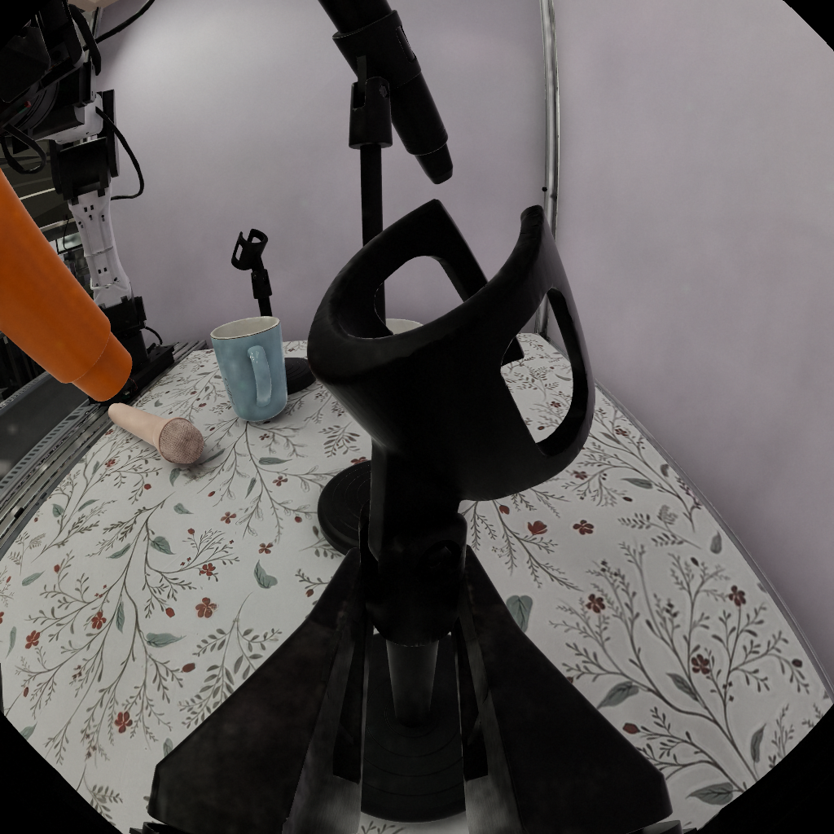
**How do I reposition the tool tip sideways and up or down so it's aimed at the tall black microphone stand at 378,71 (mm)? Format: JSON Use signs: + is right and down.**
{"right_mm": -20, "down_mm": -173}

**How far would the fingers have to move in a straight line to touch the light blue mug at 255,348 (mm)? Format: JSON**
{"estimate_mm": 329}

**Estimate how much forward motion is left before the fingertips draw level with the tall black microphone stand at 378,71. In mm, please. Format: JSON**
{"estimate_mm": 171}

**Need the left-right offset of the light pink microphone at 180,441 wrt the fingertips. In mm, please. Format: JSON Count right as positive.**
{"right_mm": -232}

